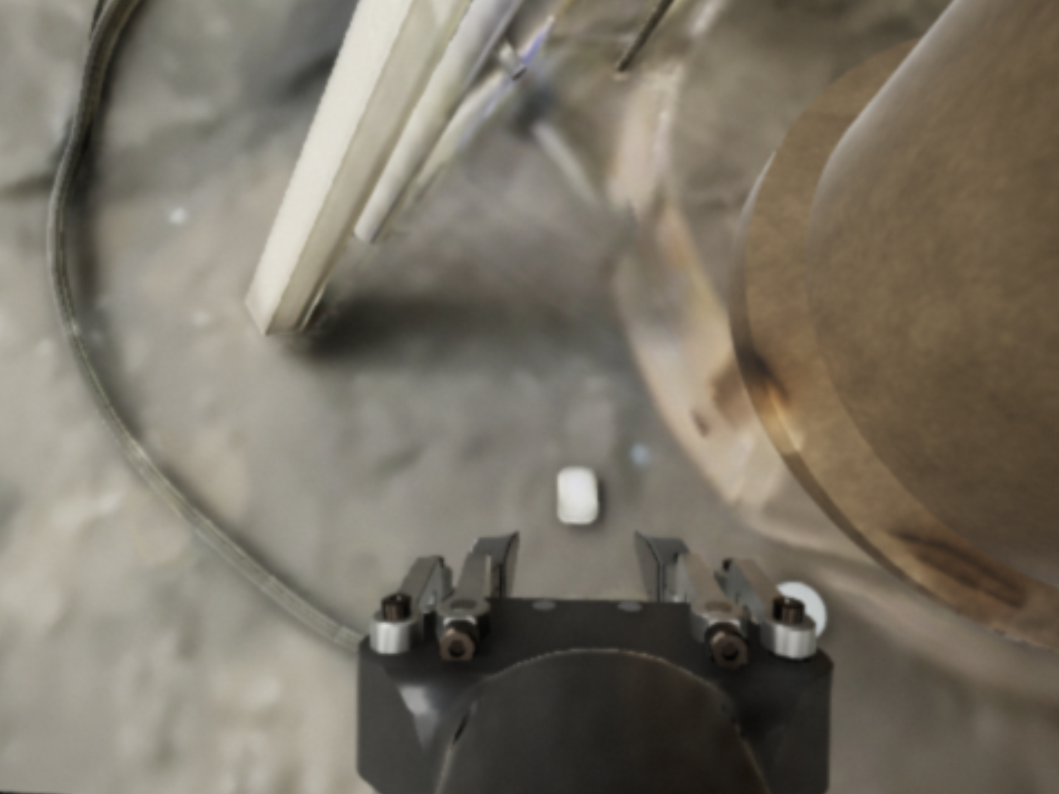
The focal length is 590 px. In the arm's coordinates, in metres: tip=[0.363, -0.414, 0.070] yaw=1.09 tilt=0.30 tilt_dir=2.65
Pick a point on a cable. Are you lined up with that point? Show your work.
Cable: pixel (90, 85)
Going straight down, the gripper lands at: (574, 539)
Offset right in the picture ≈ -0.242 m
Offset up in the picture ≈ 0.219 m
Picture right, in the arm's axes = (cos(yaw), sin(yaw)) = (cos(1.09), sin(1.09)) = (0.462, 0.887)
Picture up, in the arm's axes = (-sin(yaw), cos(yaw)) = (-0.887, 0.462)
Move = offset right × picture right + offset up × picture up = -0.242 × (0.462, 0.887) + 0.219 × (-0.887, 0.462) = (-0.306, -0.113) m
Goal = tip + move = (0.363, -0.414) + (-0.306, -0.113) = (0.057, -0.527) m
Length of the move = √((-0.306)² + (-0.113)²) = 0.326 m
Lined up (within 0.02 m)? 0.326 ≥ 0.02, so no
